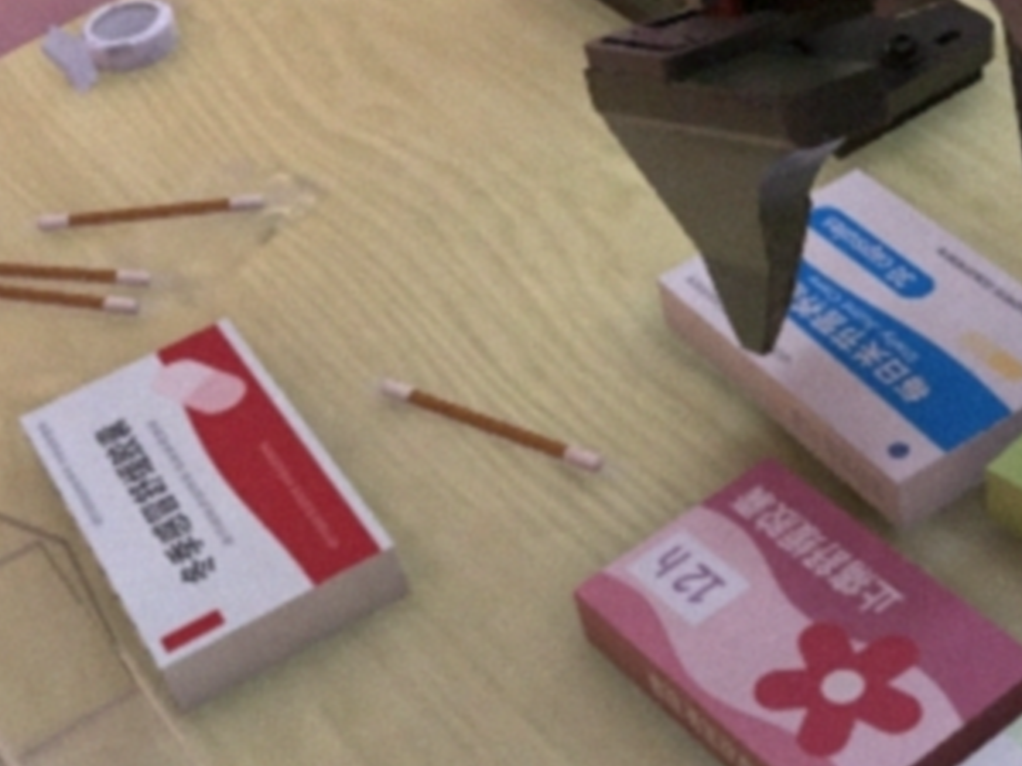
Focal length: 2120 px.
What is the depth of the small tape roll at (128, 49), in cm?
80.8
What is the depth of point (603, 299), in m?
0.674
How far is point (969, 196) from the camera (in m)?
0.682
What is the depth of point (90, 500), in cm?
61.3
